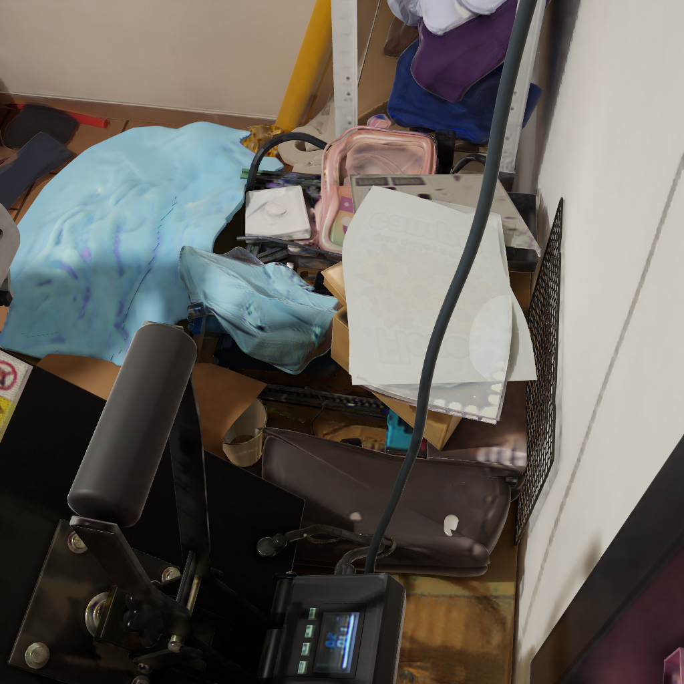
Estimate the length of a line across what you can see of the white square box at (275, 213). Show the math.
Physical size ≈ 9.5 cm
Edge pixels: (245, 216), (307, 211)
Size in pixels = sqrt((307 - 245)^2 + (216 - 211)^2) = 62 px
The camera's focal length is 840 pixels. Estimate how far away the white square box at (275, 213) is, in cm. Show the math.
Depth = focal length * physical size / size in pixels = 840 * 9.5 / 62 = 128.7 cm
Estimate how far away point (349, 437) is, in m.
1.17
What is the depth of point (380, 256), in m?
1.05
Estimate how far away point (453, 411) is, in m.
0.93
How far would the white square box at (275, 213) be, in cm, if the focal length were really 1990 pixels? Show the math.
Depth = focal length * physical size / size in pixels = 1990 * 9.5 / 62 = 304.9 cm
